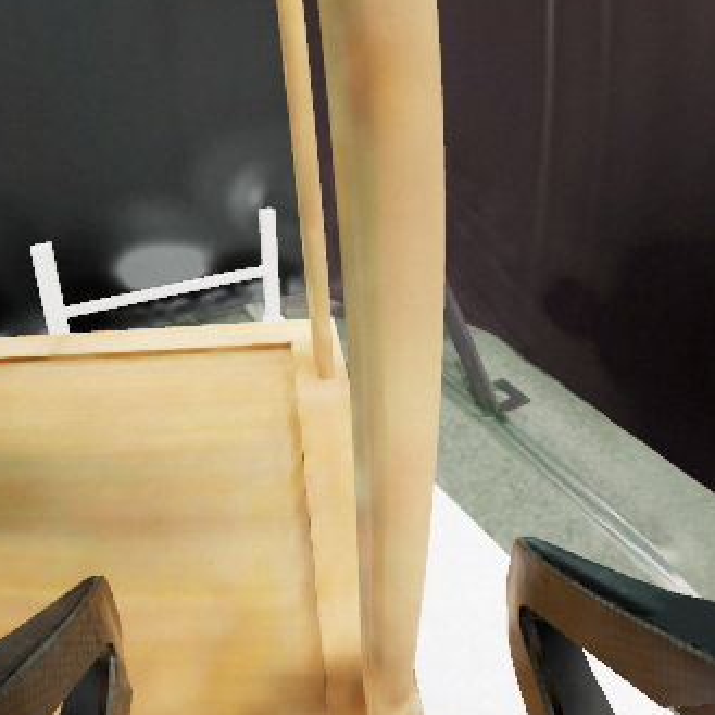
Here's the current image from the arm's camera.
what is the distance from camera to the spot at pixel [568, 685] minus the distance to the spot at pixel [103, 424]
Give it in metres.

-0.116

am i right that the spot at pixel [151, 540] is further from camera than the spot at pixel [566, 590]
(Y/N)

Y

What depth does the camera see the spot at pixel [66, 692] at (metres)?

0.060

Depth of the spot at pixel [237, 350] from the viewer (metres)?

0.242

